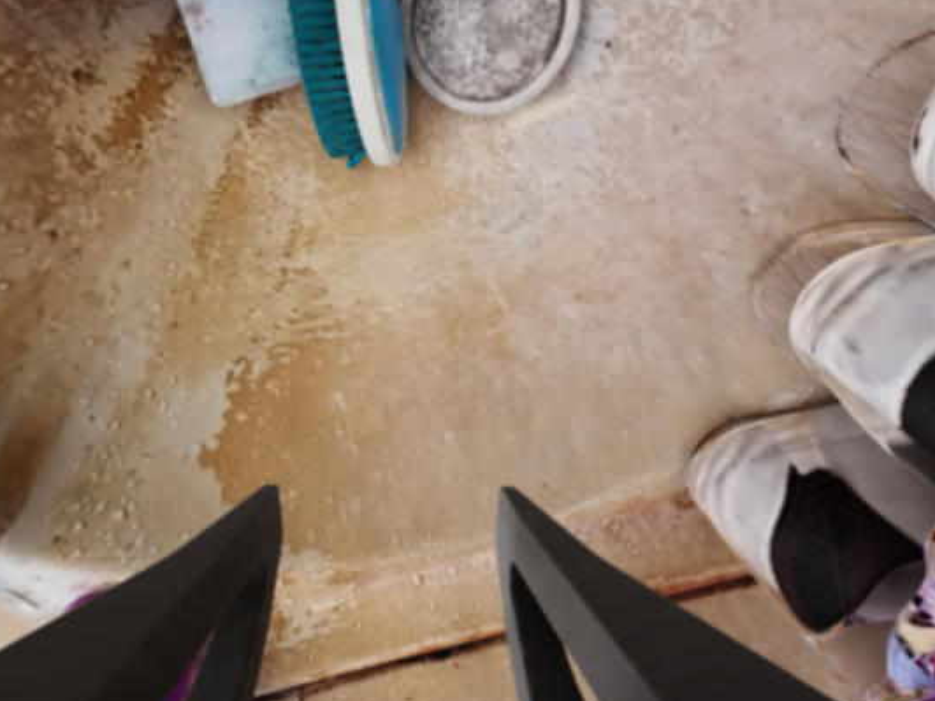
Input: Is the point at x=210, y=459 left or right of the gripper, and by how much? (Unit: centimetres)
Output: Maybe 10.2 cm to the left.
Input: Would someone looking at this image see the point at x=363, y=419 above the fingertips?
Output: Yes.
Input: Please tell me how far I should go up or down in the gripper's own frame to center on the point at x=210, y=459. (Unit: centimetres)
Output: The up/down offset of the point at x=210, y=459 from the tool axis, in the gripper frame, is 10.3 cm down.
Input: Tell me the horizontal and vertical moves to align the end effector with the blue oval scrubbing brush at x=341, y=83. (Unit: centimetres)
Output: Move the gripper 2.8 cm to the left and 8.3 cm up.
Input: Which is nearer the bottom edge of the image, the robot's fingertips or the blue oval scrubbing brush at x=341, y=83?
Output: The robot's fingertips are nearer the bottom of the image than the blue oval scrubbing brush at x=341, y=83.
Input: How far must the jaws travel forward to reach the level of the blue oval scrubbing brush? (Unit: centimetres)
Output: Approximately 22.7 cm.
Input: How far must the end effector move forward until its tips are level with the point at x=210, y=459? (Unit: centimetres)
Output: Around 16.0 cm forward.
